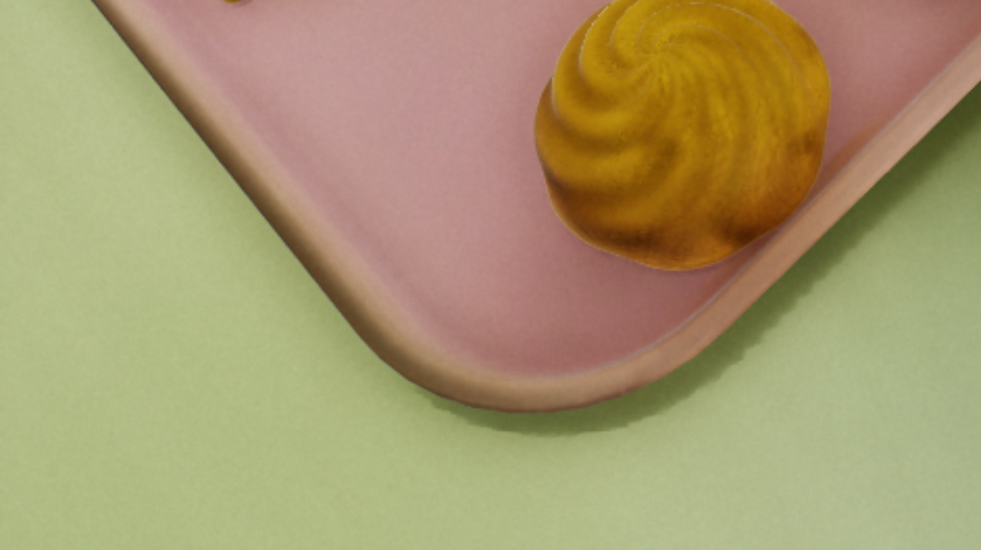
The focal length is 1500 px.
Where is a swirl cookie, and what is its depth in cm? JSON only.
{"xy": [717, 165], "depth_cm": 19.8}
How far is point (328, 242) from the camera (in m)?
0.214
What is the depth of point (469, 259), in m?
0.214
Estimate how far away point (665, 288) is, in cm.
20.4
